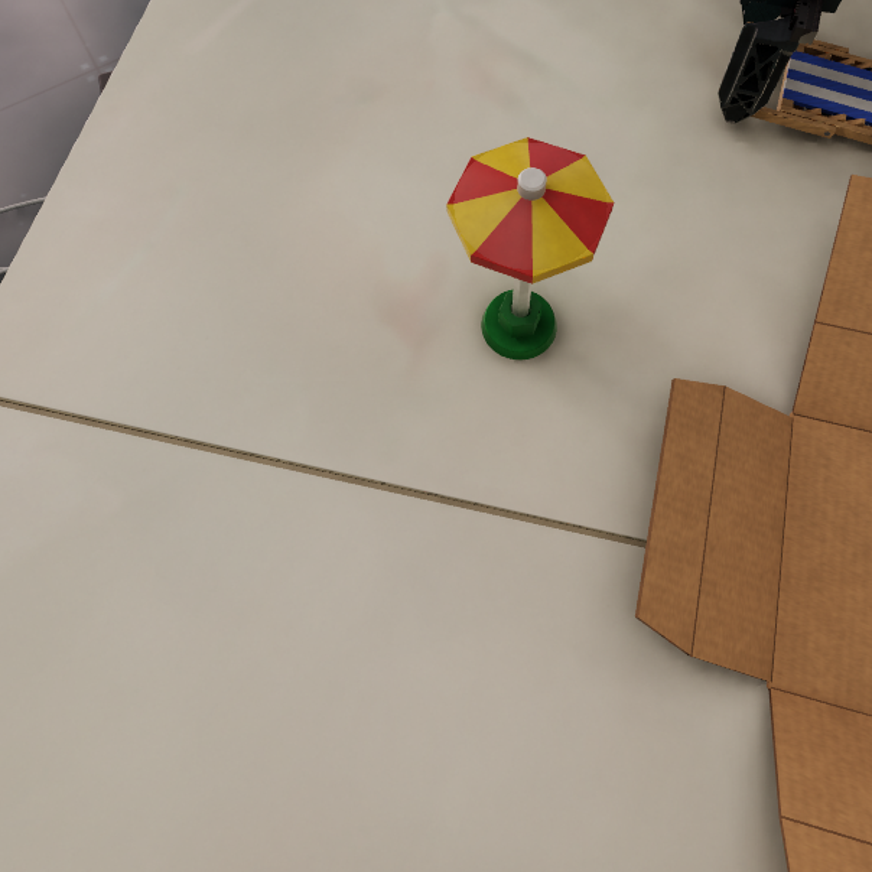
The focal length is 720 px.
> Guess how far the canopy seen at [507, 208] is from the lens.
284 millimetres
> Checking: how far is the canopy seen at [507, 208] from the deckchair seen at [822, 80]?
283 millimetres
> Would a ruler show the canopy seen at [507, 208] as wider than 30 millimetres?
yes
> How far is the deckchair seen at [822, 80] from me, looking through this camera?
448 millimetres
